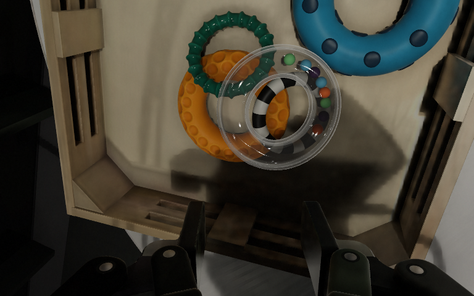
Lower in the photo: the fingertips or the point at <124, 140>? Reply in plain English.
The fingertips are lower in the photo.
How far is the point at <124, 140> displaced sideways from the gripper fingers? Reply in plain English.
My estimate is 11.1 centimeters left.
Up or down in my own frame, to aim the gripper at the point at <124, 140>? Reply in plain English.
For pointing at the point at <124, 140>, the required vertical shift in the gripper frame is down.
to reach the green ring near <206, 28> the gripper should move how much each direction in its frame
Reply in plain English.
Approximately 2.9 centimeters left, 8.1 centimeters up and 12.2 centimeters forward.
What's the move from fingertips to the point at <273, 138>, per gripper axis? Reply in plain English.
About 1.9 centimeters right, 0.7 centimeters up and 10.1 centimeters forward.
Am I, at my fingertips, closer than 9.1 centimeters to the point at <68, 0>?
no
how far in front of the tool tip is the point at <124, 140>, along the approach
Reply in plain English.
That'd be 16.8 centimeters.
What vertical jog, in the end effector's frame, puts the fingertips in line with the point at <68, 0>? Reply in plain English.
The gripper's vertical error to the point at <68, 0>, expressed in its own frame, is 10.0 centimeters up.
